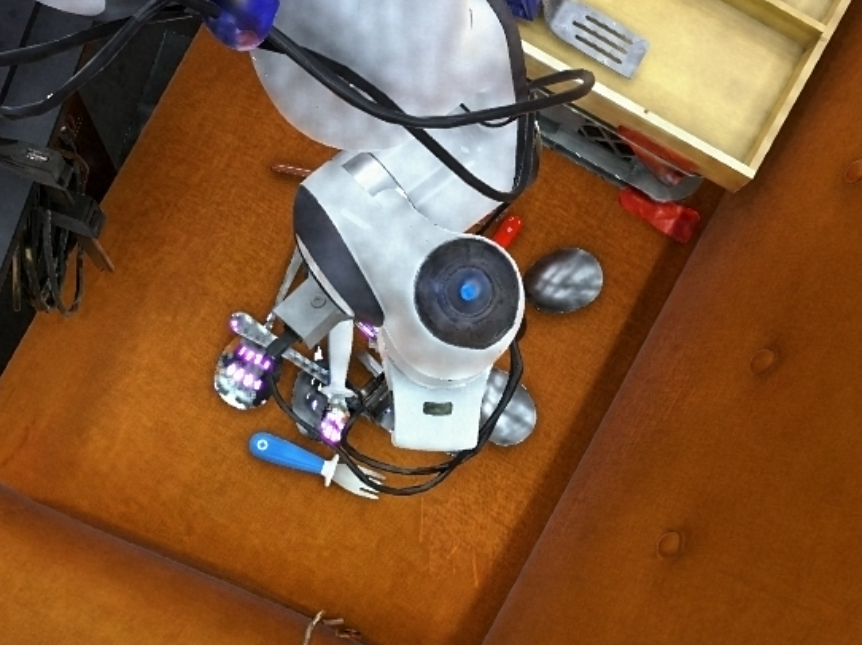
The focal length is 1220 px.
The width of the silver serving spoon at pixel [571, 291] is 7.8 cm.
